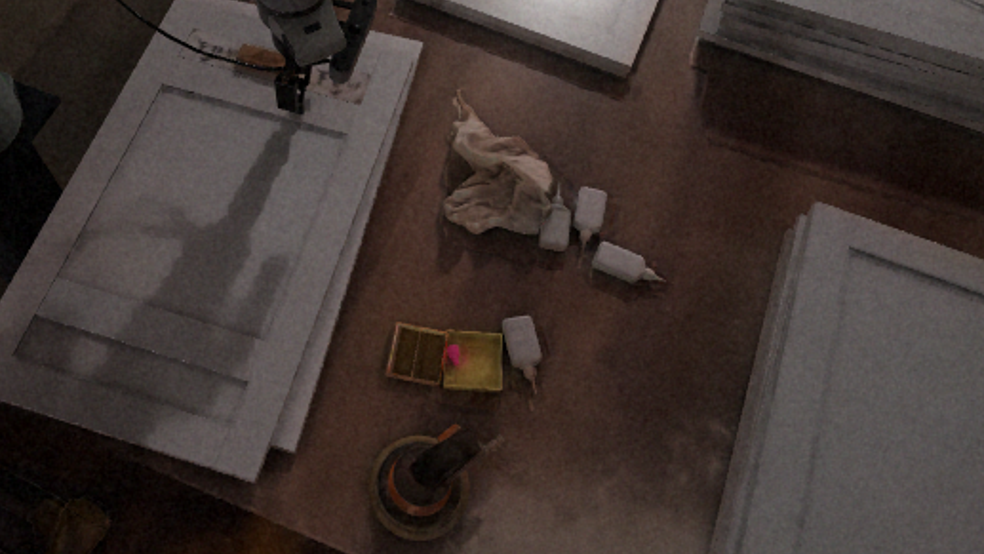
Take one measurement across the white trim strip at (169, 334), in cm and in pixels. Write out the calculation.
Real size ~ 28.6 cm
Endpoints: (46, 297), (257, 361)
Apparent size = sqrt((257 - 46)**2 + (361 - 297)**2) = 220 px
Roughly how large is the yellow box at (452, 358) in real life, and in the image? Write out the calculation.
Real size ~ 14.5 cm
Endpoints: (390, 351), (502, 364)
Apparent size = sqrt((502 - 390)**2 + (364 - 351)**2) = 113 px
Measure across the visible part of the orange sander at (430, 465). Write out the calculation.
Real size ~ 14.4 cm
Endpoints: (392, 532), (455, 424)
Apparent size = sqrt((455 - 392)**2 + (532 - 424)**2) = 125 px
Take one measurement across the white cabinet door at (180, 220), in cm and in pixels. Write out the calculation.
Real size ~ 39.1 cm
Endpoints: (70, 179), (332, 277)
Apparent size = sqrt((332 - 70)**2 + (277 - 179)**2) = 280 px
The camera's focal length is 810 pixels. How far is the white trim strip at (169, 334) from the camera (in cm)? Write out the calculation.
Distance from the camera = focal length * real size / apparent size = 810 * 28.6 / 220 = 105.3 cm
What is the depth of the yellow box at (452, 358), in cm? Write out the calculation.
Distance from the camera = focal length * real size / apparent size = 810 * 14.5 / 113 = 103.9 cm
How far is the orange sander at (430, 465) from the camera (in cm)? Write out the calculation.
Distance from the camera = focal length * real size / apparent size = 810 * 14.4 / 125 = 93.3 cm
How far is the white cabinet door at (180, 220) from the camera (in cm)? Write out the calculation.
Distance from the camera = focal length * real size / apparent size = 810 * 39.1 / 280 = 113.1 cm
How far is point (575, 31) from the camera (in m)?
1.27
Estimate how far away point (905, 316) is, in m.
1.00
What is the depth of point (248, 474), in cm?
94.4
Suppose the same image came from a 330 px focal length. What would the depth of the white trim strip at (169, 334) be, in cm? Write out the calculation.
Distance from the camera = focal length * real size / apparent size = 330 * 28.6 / 220 = 42.9 cm
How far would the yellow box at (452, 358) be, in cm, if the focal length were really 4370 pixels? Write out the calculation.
Distance from the camera = focal length * real size / apparent size = 4370 * 14.5 / 113 = 560.8 cm
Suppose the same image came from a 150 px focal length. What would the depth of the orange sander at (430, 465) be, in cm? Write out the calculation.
Distance from the camera = focal length * real size / apparent size = 150 * 14.4 / 125 = 17.3 cm
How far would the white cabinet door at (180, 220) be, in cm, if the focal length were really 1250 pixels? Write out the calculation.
Distance from the camera = focal length * real size / apparent size = 1250 * 39.1 / 280 = 174.6 cm
